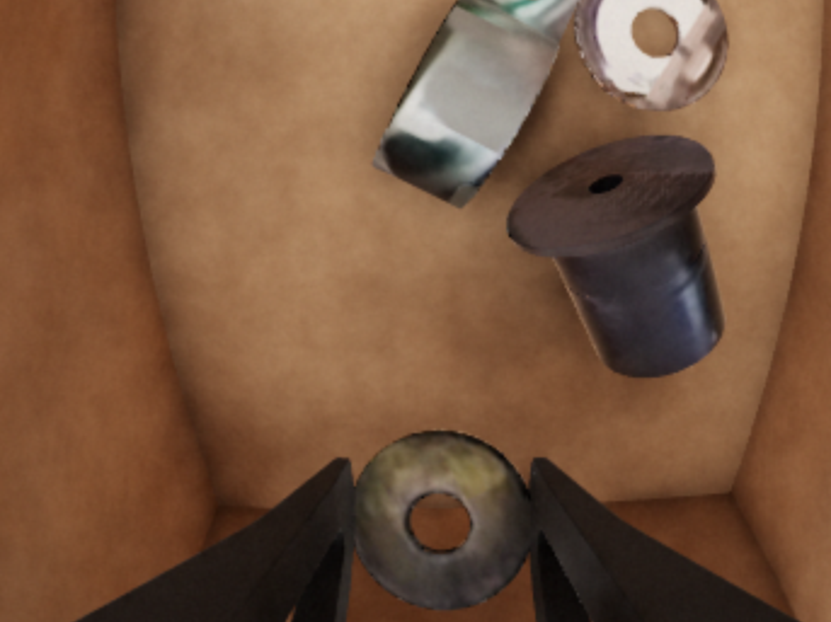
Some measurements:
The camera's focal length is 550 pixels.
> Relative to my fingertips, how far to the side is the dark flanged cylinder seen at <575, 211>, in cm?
Right 2.7 centimeters
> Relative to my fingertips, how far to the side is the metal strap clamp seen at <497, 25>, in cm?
Right 1.2 centimeters
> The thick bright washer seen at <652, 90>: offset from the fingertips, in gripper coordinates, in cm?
Right 5.1 centimeters, up 7.6 centimeters, forward 5.2 centimeters
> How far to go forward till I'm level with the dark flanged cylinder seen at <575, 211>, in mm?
25 millimeters
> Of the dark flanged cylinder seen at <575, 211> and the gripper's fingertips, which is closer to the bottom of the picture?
The gripper's fingertips
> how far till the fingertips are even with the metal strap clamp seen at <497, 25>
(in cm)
4.3 centimeters
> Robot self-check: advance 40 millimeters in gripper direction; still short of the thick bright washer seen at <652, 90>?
Yep
